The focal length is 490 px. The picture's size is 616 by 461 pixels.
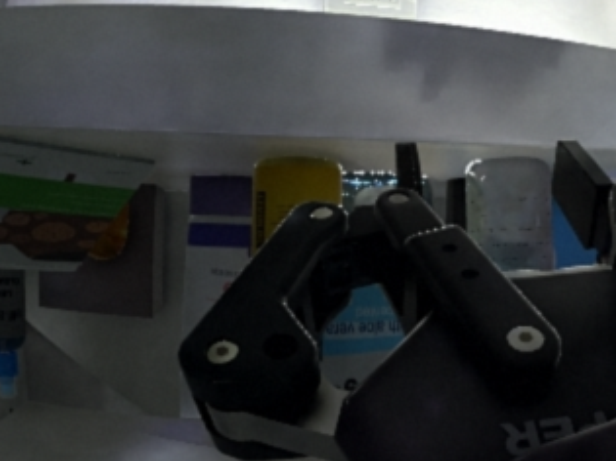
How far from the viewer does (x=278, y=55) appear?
197mm

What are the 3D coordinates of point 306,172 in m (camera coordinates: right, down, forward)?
(-0.001, -0.028, 0.236)

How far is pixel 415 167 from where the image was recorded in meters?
0.139

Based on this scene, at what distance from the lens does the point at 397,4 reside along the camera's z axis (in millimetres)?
511

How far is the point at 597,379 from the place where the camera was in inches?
2.64

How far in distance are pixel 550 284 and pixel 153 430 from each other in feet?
1.472

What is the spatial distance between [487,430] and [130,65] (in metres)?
0.189

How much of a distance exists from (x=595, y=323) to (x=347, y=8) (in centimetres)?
50.4

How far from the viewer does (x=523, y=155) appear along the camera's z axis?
0.234 metres

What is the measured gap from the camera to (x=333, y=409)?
0.262 ft

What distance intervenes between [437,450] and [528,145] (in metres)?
0.180

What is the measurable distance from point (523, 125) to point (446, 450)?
0.182 meters

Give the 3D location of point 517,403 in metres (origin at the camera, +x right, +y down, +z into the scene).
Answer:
(0.030, 0.027, 0.067)

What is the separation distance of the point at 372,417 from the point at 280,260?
41 millimetres

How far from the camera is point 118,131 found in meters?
0.194

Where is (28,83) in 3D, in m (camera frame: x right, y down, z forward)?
(-0.125, -0.058, 0.187)

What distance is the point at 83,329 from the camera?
0.479 metres

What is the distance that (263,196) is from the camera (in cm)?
24.3
